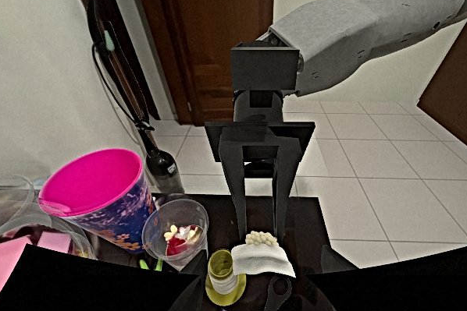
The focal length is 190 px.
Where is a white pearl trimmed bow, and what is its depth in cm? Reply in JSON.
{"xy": [266, 246], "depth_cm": 12.4}
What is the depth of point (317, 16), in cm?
25.1
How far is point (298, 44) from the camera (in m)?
0.24
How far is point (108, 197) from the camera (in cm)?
28.5
